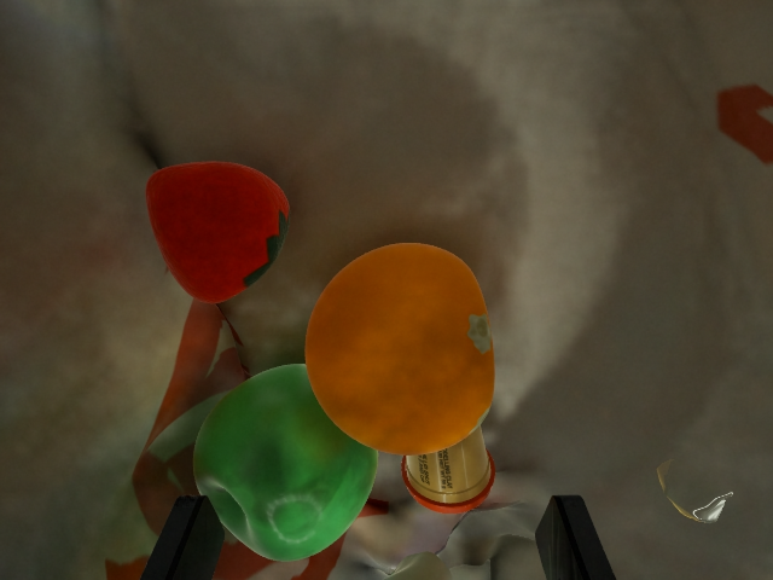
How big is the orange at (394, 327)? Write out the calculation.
Physical span: about 6.8 cm
Opposite edges: (381, 247), (416, 455)
Apparent span = sqrt((416 - 381)^2 + (455 - 247)^2) = 211 px
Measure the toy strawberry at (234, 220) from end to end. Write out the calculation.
Physical span: about 4.0 cm
Opposite edges: (158, 246), (288, 203)
Apparent span = sqrt((288 - 158)^2 + (246 - 203)^2) = 137 px
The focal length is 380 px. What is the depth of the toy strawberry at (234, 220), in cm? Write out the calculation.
Distance from the camera = focal length * physical span / apparent span = 380 * 4.0 / 137 = 11.1 cm
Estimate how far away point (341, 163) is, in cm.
14.1
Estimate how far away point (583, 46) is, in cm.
11.8
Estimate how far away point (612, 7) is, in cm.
11.0
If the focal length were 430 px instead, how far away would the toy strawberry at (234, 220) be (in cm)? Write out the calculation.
Distance from the camera = focal length * physical span / apparent span = 430 * 4.0 / 137 = 12.6 cm
